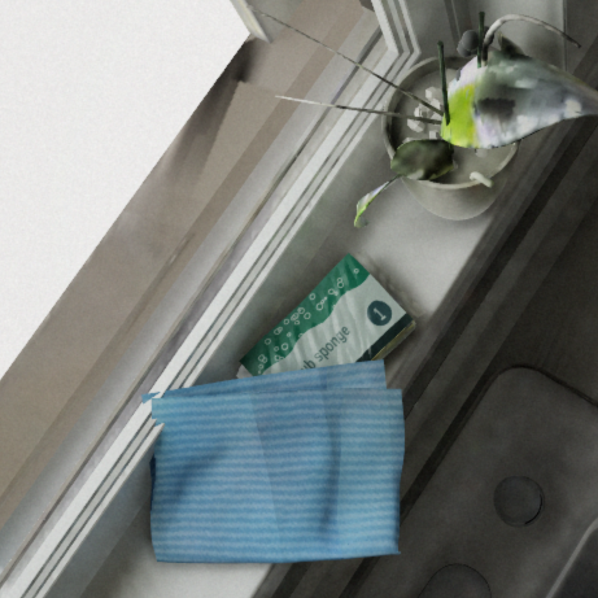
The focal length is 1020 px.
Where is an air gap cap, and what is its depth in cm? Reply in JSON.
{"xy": [509, 498], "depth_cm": 87.8}
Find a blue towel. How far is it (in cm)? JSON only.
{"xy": [270, 479], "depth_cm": 69.9}
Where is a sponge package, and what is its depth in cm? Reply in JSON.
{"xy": [365, 323], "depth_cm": 72.0}
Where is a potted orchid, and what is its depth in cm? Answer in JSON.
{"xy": [465, 167], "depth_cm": 66.4}
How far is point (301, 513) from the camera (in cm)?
69.9
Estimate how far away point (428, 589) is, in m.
0.91
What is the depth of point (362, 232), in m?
0.77
